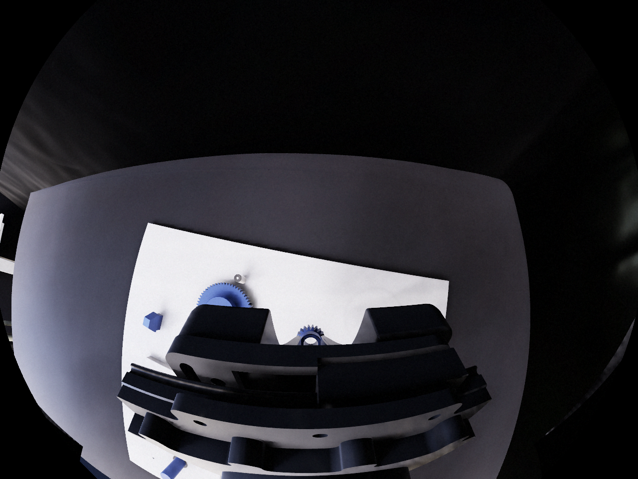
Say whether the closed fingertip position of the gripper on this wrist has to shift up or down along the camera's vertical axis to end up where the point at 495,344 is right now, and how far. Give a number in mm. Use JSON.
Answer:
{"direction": "down", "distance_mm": 71}

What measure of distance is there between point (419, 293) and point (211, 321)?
0.231 m

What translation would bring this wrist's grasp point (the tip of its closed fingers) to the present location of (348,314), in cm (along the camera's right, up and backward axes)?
(3.7, -0.4, -6.8)

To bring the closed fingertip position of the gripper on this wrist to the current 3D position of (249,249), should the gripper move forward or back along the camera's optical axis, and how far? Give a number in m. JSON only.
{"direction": "forward", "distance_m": 0.081}

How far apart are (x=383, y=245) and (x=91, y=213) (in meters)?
0.461

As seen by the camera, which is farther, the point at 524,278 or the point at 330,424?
the point at 524,278

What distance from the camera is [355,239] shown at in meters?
0.248

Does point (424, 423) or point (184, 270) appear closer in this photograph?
point (424, 423)

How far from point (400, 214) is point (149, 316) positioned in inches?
12.31

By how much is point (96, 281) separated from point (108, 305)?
0.049 metres

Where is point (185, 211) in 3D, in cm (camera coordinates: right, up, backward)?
(-16.9, 3.6, -24.8)

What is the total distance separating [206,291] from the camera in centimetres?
20.8

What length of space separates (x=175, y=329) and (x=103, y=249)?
0.184 metres

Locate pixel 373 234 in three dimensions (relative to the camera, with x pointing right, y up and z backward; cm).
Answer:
(6.2, 0.6, -25.1)

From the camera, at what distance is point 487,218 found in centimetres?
26.7

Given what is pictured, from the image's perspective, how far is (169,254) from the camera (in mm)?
225

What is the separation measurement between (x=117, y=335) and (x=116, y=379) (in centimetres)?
7.1

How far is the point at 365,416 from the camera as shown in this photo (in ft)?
0.085

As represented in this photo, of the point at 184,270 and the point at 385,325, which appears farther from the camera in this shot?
the point at 184,270

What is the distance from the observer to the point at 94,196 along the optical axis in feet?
0.815

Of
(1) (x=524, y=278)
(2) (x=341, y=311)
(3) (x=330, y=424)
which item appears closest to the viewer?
(3) (x=330, y=424)

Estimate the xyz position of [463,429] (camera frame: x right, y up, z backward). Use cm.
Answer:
(2.8, -3.7, -2.6)

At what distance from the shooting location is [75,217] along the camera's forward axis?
0.773 ft

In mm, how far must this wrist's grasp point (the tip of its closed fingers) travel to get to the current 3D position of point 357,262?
113

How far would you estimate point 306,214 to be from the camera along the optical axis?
0.253m

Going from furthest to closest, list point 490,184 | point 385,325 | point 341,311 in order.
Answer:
point 490,184 → point 341,311 → point 385,325

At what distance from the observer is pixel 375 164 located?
0.277 metres
